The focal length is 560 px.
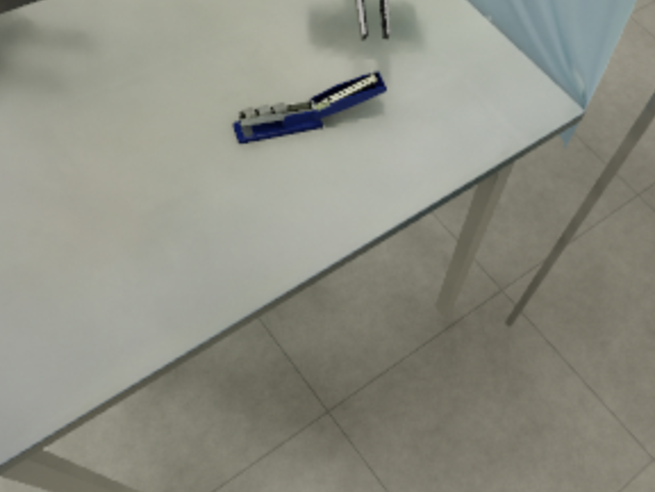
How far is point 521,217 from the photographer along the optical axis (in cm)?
167.6

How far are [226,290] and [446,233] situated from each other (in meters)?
1.047

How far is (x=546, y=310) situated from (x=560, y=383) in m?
0.217

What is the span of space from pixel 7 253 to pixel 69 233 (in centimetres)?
7.2

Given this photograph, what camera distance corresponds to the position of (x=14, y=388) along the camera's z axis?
2.168 ft

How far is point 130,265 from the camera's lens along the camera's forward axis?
743 mm

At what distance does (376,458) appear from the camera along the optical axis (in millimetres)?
1301

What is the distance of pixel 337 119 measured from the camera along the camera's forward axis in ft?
2.858

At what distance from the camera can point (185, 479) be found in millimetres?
1294

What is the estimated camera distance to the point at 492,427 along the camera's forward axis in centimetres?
133.3

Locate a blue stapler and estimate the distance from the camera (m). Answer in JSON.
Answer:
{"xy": [280, 124], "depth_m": 0.855}

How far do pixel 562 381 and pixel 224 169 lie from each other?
105.9cm

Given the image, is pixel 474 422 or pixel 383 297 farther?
pixel 383 297

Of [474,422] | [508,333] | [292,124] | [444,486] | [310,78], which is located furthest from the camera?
[508,333]

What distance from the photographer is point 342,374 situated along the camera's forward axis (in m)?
1.421

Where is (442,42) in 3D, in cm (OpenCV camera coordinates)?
(19.5, -32.2, 96.0)

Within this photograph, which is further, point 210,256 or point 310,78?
point 310,78

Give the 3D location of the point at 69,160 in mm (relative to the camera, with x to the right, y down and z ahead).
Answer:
(-332, -103, 831)
